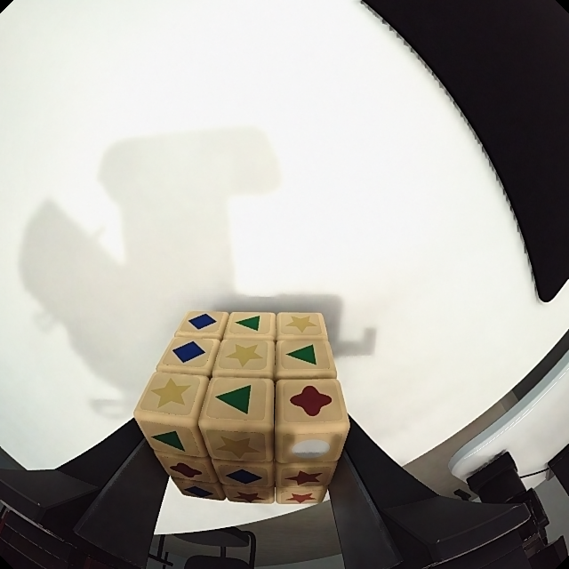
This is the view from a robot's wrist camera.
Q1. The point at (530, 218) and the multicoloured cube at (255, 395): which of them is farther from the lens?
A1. the point at (530, 218)

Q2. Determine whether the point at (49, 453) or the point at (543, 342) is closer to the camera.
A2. the point at (543, 342)

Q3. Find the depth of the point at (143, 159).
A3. 3.8 inches

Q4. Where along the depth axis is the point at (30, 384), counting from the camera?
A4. 6.1 inches

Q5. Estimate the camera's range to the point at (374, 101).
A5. 3.5 inches

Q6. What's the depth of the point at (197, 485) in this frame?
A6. 2.9 inches

